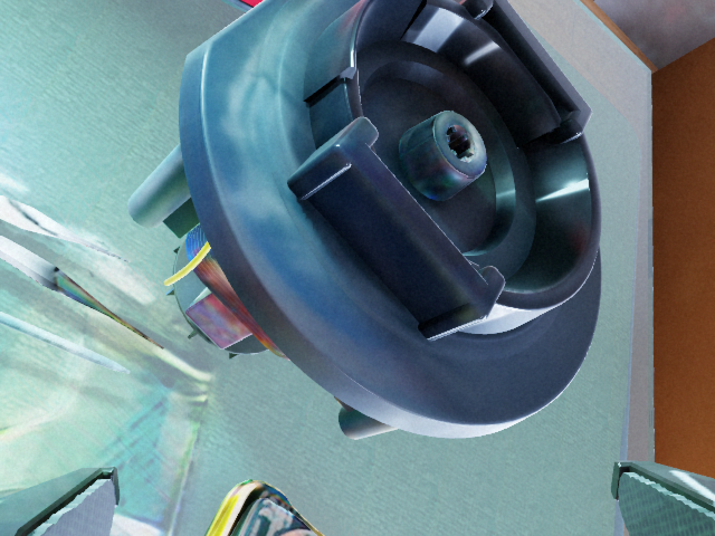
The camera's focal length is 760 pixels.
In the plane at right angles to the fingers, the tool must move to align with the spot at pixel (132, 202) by 0.070 m to the left and 0.003 m up.
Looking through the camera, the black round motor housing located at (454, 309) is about 0.211 m away.
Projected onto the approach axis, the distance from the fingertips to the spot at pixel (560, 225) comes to 0.166 m.
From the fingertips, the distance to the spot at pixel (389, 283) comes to 0.113 m.
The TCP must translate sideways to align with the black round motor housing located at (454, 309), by 0.029 m to the right.
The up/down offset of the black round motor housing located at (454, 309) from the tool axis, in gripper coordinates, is 0.016 m down.
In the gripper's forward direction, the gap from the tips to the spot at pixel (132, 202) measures 0.152 m.
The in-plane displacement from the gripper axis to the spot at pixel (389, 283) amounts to 0.011 m to the right and 0.011 m down.
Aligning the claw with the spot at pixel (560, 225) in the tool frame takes 0.077 m to the right and 0.010 m down.
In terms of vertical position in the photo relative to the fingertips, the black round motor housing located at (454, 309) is further up.
